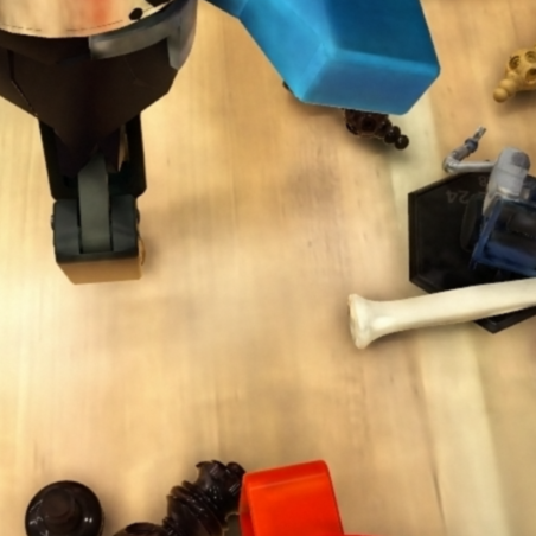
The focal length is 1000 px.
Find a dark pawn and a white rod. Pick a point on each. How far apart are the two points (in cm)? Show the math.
Dark pawn: at (68, 516), depth ≈ 37.4 cm
White rod: at (464, 305), depth ≈ 44.0 cm
Difference in the image plane ≈ 17.6 cm
Depth difference = 44.0 − 37.4 = 6.6 cm
Total distance = √(difference in the image plane² + depth difference²) = √(17.6² + 6.6²) = 18.8 cm
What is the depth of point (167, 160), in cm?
48.7
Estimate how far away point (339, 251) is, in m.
0.47
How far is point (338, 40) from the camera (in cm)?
26.6
